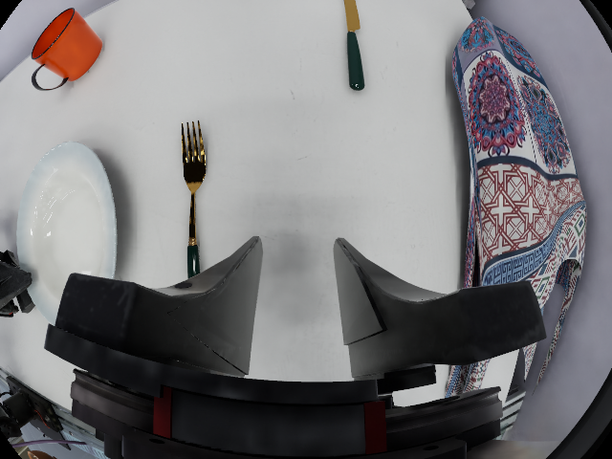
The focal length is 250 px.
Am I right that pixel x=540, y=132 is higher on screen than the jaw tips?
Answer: yes
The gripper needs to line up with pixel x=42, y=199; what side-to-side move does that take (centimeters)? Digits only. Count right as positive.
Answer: -32.6
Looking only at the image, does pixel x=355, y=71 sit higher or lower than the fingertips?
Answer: higher
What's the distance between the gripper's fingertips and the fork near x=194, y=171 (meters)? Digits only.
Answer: 0.140
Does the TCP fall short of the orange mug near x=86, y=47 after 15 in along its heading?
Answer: no
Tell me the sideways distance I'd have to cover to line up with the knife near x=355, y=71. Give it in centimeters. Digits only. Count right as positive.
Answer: 5.5
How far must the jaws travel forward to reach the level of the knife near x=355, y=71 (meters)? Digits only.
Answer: 0.179
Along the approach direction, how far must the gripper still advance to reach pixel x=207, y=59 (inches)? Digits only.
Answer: 8.1
